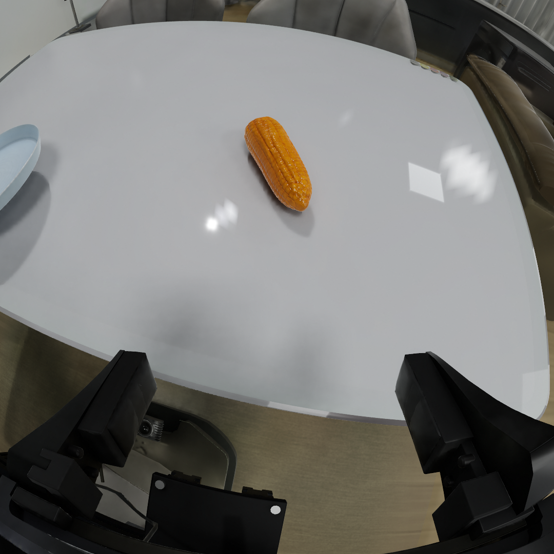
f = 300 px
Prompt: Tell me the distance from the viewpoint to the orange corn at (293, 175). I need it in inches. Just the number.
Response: 10.8

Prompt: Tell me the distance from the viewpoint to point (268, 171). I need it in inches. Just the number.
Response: 11.3

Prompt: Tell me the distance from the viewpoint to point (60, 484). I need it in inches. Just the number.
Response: 1.9

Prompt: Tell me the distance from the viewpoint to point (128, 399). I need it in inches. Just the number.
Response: 3.4

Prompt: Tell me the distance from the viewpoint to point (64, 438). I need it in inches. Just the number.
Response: 2.5

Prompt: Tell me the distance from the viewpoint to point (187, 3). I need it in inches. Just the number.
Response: 26.3

